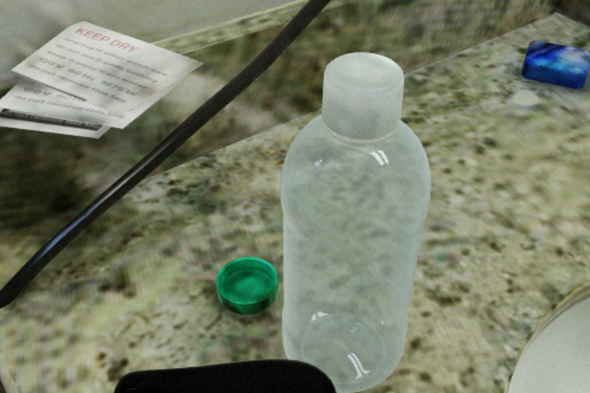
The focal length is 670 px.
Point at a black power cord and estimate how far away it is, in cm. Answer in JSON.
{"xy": [22, 276], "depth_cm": 35.2}
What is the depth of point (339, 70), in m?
0.234
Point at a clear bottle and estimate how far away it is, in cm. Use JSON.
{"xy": [326, 196], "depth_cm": 24.1}
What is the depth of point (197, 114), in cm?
35.4
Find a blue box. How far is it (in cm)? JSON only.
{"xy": [562, 68], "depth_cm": 52.6}
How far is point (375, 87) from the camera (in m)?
0.226
